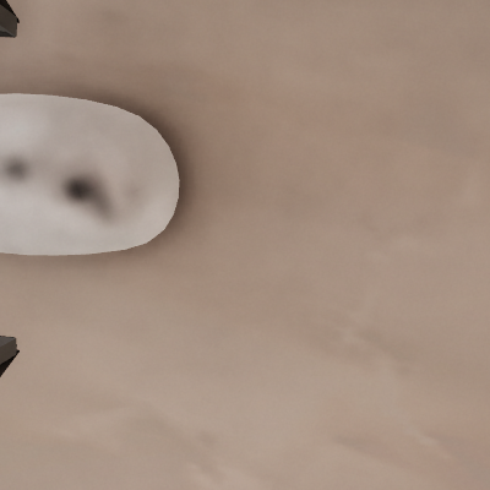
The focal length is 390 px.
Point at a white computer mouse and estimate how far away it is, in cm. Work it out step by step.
Position in the image: (26, 177)
Edges: (28, 94), (28, 254)
Size in the image = 254 − 94 = 160 px
Actual size ≈ 5.8 cm
Depth = focal length × actual size ÷ size in the image = 390 × 5.8 ÷ 160 = 14.1 cm
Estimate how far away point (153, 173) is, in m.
0.143
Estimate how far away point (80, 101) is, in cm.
14.4
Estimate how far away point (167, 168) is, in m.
0.147
